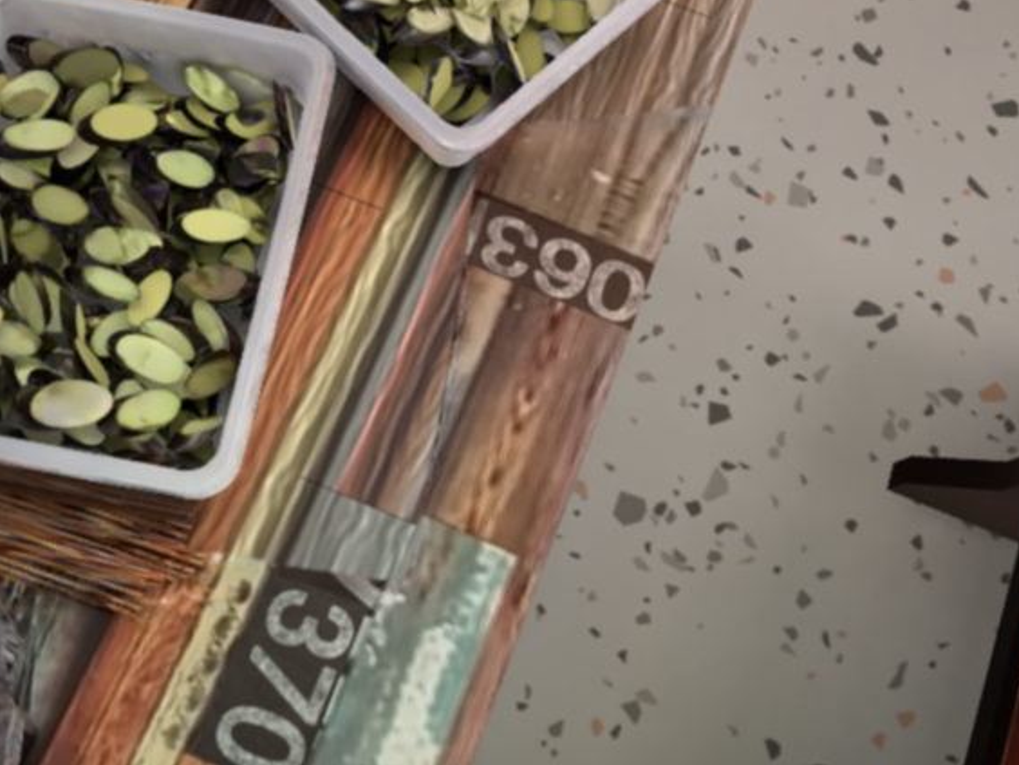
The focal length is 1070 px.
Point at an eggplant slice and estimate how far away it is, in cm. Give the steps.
Location: (130, 118)
Edges: (77, 124), (156, 124)
Apparent size = 156 - 77 = 79 px
Physical size ~ 5.1 cm
Depth = focal length * physical size / apparent size = 1070 * 5.1 / 79 = 69.1 cm
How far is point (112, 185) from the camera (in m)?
0.70
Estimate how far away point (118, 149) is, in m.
0.76
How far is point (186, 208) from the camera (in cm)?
73.3
